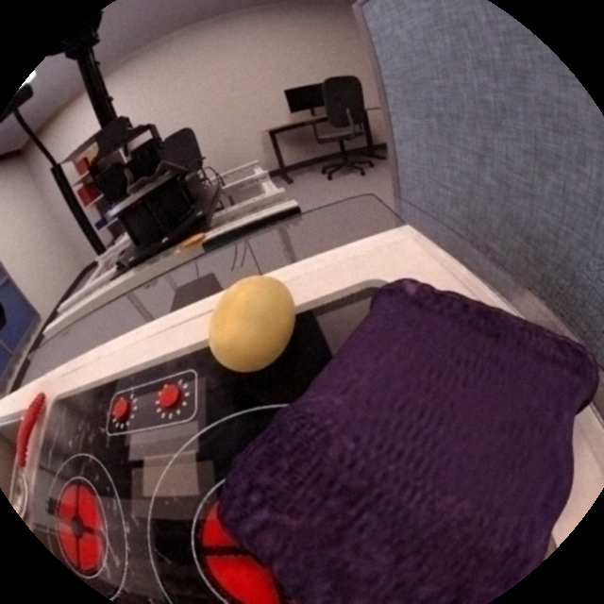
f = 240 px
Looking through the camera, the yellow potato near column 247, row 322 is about 8.6 centimetres away.
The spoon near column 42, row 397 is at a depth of 12.2 centimetres.
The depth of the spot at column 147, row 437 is 8.6 centimetres.
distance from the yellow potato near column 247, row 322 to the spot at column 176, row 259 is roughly 20.9 centimetres
